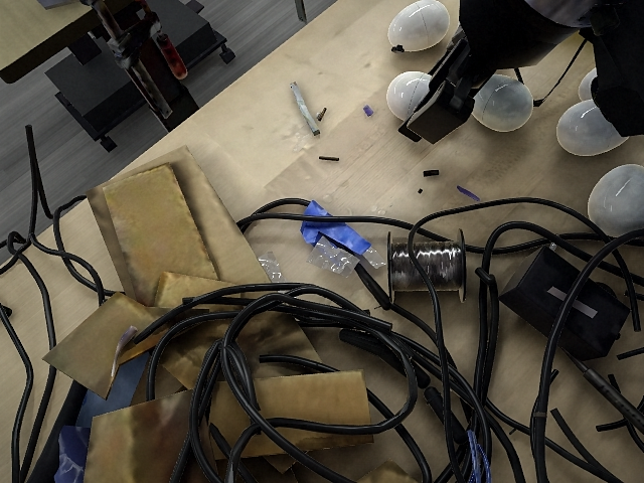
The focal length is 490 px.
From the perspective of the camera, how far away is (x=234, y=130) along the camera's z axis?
1.666ft

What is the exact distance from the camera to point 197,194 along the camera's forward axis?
44.6cm

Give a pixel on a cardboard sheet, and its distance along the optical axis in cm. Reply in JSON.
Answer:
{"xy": [147, 220], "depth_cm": 42.9}

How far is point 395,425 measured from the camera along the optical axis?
1.007ft

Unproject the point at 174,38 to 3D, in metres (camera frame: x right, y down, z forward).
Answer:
(-0.544, -0.748, 1.799)

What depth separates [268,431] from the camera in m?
0.29

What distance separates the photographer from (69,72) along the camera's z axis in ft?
5.99

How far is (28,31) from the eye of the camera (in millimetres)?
692

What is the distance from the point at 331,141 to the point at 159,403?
0.28 meters

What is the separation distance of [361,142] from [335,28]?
16.6cm

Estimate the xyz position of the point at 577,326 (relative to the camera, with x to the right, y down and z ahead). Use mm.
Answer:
(166, 55, 318)

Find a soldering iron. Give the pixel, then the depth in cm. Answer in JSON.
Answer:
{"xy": [592, 379], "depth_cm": 31.7}

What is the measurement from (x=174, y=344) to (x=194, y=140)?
23.3cm

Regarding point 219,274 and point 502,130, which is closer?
point 219,274

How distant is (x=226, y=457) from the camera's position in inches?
12.06

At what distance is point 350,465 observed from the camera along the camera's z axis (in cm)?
34.3

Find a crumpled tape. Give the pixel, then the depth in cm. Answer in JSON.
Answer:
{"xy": [324, 258], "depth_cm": 40.4}

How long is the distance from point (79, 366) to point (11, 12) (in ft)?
2.09

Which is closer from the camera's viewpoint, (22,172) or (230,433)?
(230,433)

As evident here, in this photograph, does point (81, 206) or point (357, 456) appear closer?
point (357, 456)
